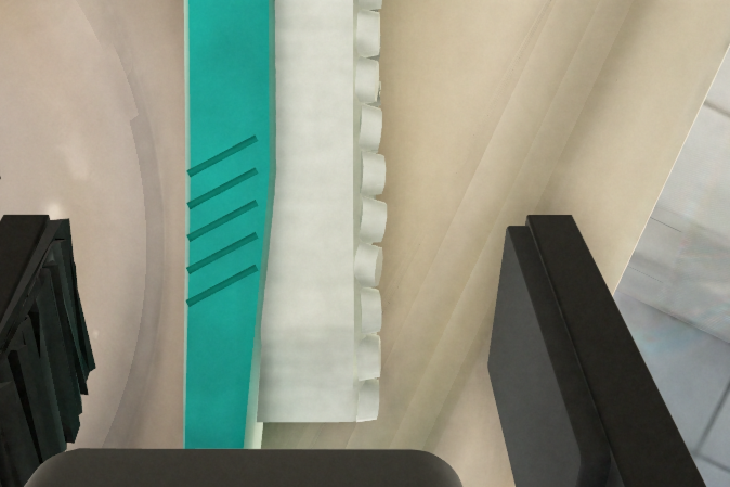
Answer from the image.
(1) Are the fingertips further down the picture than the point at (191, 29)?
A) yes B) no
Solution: A
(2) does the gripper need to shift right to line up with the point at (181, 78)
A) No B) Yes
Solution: A
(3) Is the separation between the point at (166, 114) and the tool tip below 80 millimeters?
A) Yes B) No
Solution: B
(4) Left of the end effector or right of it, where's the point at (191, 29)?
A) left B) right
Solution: A
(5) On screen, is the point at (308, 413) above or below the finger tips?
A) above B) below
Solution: B
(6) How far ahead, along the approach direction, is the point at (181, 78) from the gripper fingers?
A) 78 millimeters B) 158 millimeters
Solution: A
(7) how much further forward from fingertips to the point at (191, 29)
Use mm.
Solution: 11 millimeters
